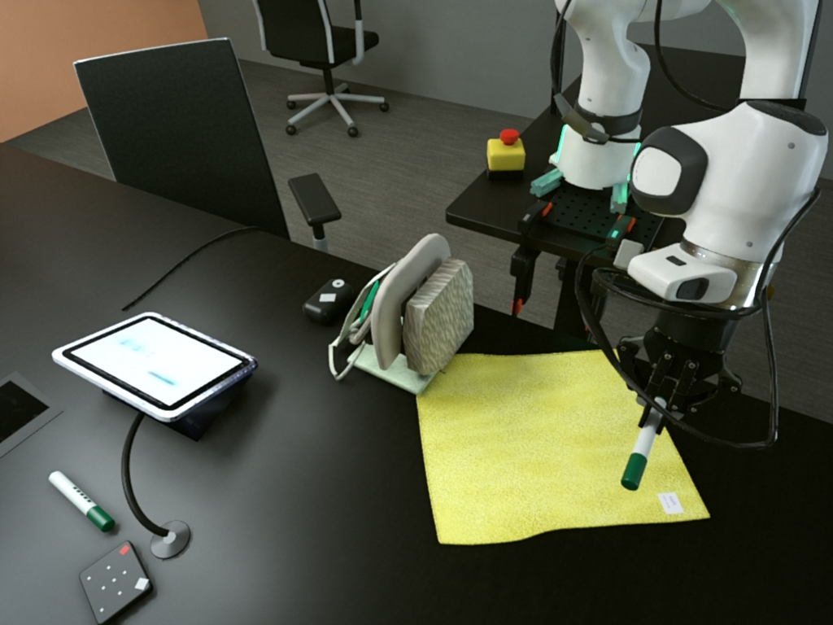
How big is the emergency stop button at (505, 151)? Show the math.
Physical size: about 10.3 cm
Edges: (505, 129), (505, 180)
Size in the image = 180 - 129 = 51 px
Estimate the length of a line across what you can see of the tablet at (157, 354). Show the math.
Physical size: about 16.9 cm
Edges: (130, 407), (175, 321)
Size in the image = sqrt((175 - 130)^2 + (407 - 321)^2) = 97 px
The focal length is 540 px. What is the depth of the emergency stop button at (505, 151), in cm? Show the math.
Distance from the camera = focal length * physical size / size in the image = 540 * 10.3 / 51 = 109.1 cm
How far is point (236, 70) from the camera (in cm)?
152.0
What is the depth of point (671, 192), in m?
0.534
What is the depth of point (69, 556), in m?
0.713
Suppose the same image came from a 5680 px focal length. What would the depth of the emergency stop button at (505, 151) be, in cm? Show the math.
Distance from the camera = focal length * physical size / size in the image = 5680 * 10.3 / 51 = 1147.1 cm
